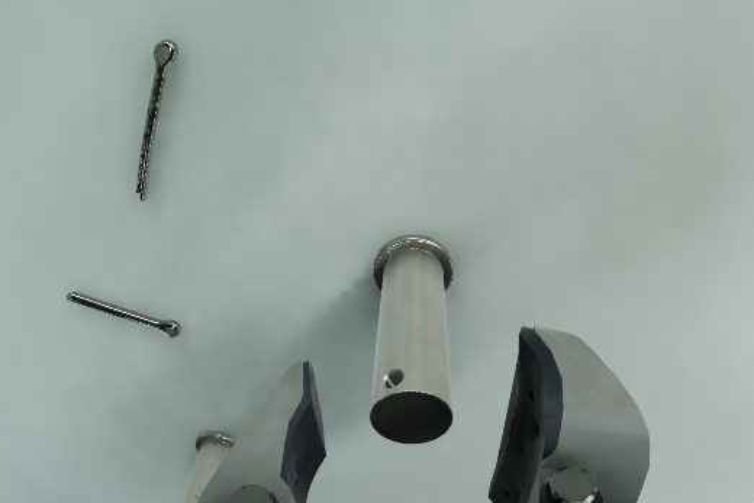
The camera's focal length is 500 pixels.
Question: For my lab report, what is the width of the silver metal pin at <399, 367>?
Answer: 1.8 centimeters

